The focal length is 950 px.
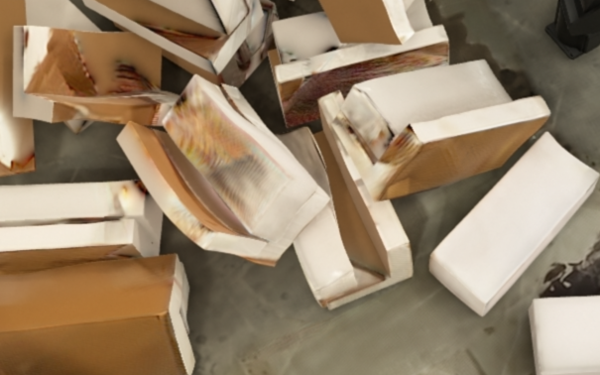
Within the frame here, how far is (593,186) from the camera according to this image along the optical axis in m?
1.186

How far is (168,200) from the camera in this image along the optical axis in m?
1.124

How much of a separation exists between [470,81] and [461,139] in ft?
0.452

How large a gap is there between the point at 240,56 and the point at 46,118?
289 millimetres

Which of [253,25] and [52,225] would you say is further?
[253,25]

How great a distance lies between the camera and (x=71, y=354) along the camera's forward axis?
113.6cm

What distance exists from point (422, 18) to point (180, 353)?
540 mm

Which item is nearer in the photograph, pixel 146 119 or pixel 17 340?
pixel 17 340

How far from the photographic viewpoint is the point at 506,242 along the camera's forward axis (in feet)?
3.773

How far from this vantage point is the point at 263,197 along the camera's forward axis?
3.583 ft

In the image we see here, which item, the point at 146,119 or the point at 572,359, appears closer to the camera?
the point at 572,359

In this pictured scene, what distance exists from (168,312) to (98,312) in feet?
0.269

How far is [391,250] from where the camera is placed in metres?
1.103

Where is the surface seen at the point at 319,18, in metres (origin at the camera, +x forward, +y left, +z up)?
(1.295, -0.027, 0.233)

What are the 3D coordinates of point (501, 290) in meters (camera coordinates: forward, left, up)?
(1.138, -0.243, -0.124)

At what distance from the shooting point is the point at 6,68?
123.7 cm

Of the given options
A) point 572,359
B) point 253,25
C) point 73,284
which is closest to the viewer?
point 572,359

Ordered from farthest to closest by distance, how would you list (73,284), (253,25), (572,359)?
(253,25)
(73,284)
(572,359)

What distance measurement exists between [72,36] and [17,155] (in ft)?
0.569

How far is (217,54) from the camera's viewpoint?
3.957 ft

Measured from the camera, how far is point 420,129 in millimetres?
1041

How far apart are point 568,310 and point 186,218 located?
458mm

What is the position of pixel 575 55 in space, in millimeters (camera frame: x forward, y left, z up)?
(1293, -384, 184)
